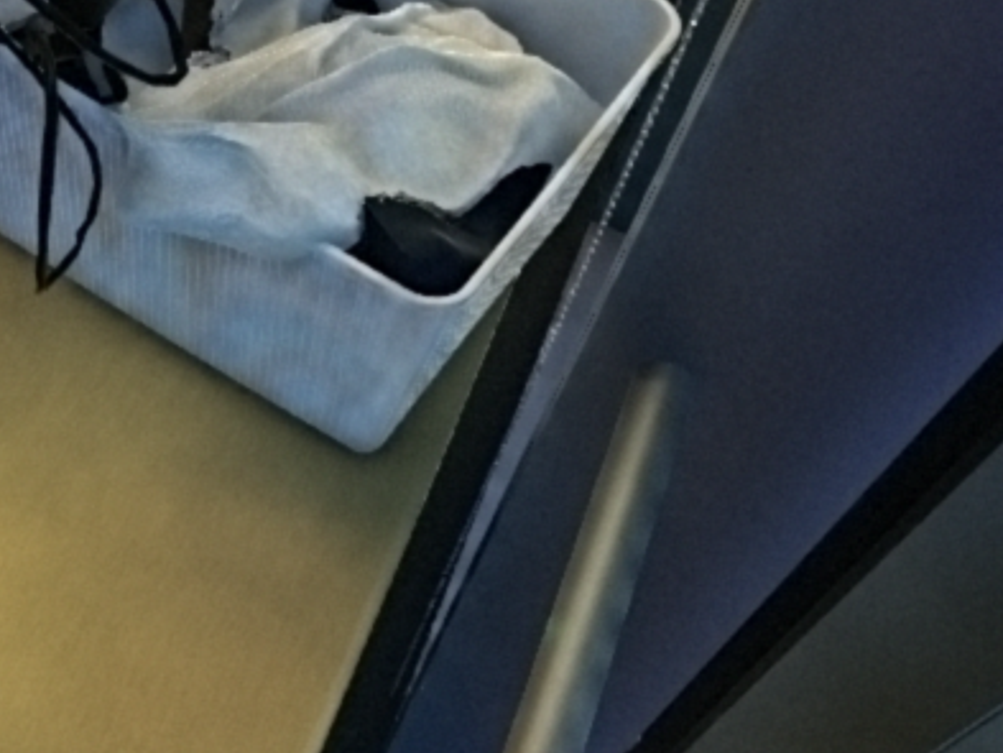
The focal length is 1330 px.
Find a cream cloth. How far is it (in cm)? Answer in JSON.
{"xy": [442, 70], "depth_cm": 69.7}
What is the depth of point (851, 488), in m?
0.651
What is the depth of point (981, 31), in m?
0.448
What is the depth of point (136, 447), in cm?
76.9
